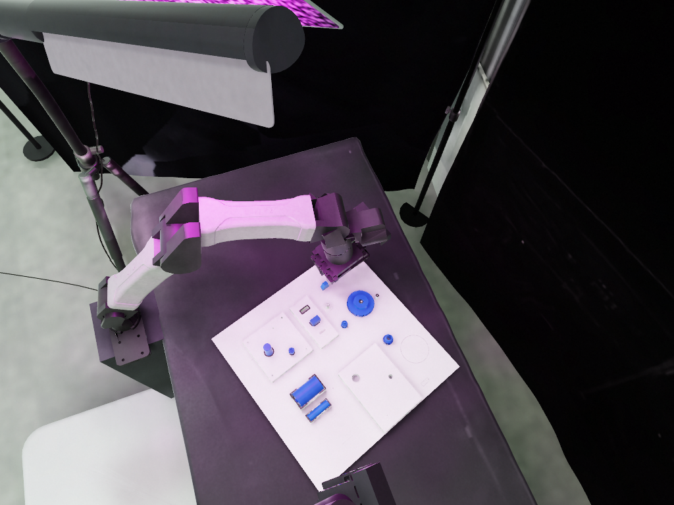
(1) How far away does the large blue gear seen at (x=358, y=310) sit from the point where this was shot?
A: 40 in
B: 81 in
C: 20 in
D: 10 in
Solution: A
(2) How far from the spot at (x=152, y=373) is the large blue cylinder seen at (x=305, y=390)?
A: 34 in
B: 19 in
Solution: B
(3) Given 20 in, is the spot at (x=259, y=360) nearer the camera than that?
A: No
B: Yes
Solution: A
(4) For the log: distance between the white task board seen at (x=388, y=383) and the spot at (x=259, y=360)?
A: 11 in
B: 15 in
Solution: A
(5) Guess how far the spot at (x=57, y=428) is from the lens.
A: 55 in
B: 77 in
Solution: A
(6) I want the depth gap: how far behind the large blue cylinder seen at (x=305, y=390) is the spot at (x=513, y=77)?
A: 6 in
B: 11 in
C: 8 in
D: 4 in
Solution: C
